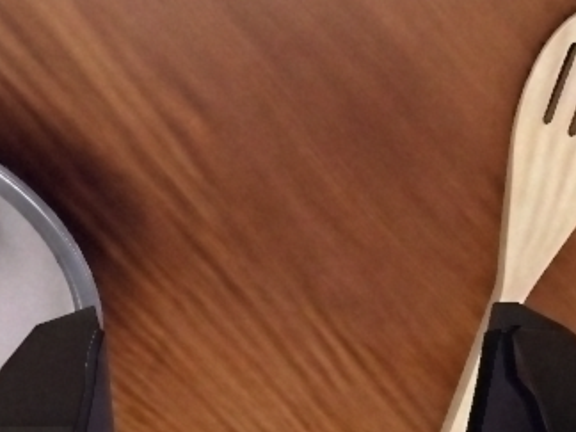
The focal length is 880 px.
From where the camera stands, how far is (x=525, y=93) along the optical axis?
20.2 centimetres

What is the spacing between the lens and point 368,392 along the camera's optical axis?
252mm

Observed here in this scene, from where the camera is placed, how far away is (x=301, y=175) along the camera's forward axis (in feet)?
0.703

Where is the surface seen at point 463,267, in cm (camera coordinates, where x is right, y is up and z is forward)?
(4.5, -1.3, 23.2)

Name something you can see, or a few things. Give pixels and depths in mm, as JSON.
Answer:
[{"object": "wooden slotted spoon", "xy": [536, 216], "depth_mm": 219}]

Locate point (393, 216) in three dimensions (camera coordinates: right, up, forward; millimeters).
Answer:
(26, 0, 222)

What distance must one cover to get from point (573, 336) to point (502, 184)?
0.106 m

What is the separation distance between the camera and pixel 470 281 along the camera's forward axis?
0.769ft

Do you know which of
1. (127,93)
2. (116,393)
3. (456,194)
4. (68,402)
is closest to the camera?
(68,402)

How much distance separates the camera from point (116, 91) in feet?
0.654

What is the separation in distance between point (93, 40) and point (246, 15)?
0.113 ft

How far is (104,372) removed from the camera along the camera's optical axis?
11.7 cm

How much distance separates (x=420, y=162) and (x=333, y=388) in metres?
0.073

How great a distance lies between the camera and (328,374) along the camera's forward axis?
247mm

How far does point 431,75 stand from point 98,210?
8.6 centimetres

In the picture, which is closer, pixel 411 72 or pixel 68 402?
pixel 68 402

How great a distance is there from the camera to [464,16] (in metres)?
0.197

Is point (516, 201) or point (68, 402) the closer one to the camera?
point (68, 402)
